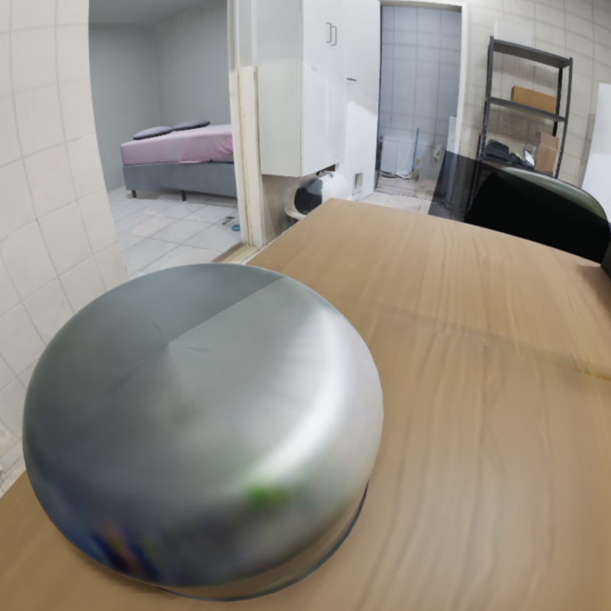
Find which of the round metal container @ [175, 454] and the spot at pixel [539, 455] lies farther from the camera.
spot at pixel [539, 455]
Compute the depth of the spot at pixel [550, 498] in camera coordinates. [cm]
8.2
The spot at pixel [455, 440] and the spot at pixel [435, 541]: which one is nearer to the camera?
spot at pixel [435, 541]
the depth at the spot at pixel [563, 375] in cm?
13.5
Distance from camera: which is greater, the spot at pixel [508, 449] or the spot at pixel [506, 372]?
spot at pixel [506, 372]
